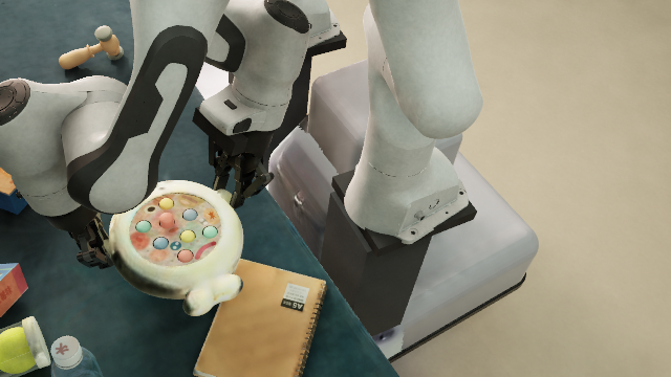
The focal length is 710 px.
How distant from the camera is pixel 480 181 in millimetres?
1840

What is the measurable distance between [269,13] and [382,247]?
0.443 m

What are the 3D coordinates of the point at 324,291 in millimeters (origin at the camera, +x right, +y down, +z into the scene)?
(-18, 167, 1141)

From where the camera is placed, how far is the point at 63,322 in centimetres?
107.1

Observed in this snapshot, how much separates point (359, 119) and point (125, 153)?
65.2cm

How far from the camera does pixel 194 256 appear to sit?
1048 millimetres

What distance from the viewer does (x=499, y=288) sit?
5.891ft

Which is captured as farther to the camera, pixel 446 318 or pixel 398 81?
pixel 446 318

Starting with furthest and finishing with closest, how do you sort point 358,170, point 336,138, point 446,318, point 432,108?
point 446,318, point 336,138, point 358,170, point 432,108

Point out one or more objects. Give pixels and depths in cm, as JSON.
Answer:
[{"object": "wooden mallet", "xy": [81, 57], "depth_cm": 139.0}, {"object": "white toy", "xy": [177, 217], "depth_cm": 108.9}]

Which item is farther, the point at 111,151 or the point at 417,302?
the point at 417,302

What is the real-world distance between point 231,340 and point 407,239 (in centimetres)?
34.0

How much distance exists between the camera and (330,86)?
4.616 ft

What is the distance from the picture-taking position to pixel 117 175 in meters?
0.783

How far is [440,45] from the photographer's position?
2.886 feet

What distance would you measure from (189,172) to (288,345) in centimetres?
38.6

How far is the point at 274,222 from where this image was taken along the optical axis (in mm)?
1223

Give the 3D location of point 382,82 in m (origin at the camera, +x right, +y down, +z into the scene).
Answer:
(0.068, -0.155, 1.027)
